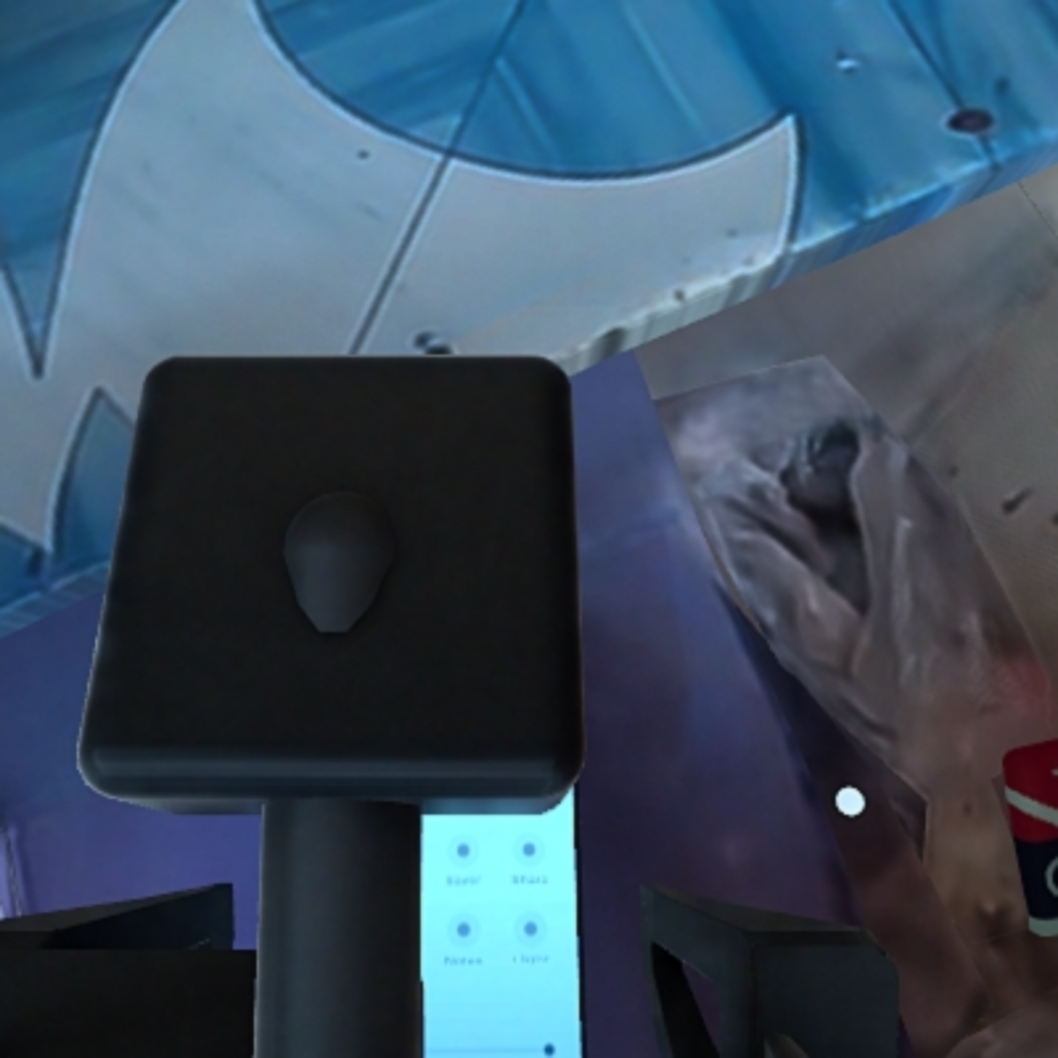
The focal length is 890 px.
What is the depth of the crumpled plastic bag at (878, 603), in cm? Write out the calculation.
Real size ≈ 16.4 cm
Endpoints: (747, 373), (1012, 837)
Size in the image = sqrt((1012 - 747)^2 + (837 - 373)^2) = 534 px
Depth = focal length * real size / size in the image = 890 * 16.4 / 534 = 27.3 cm
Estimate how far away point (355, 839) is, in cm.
7.2
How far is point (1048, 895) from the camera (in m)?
0.268
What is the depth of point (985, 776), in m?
0.270
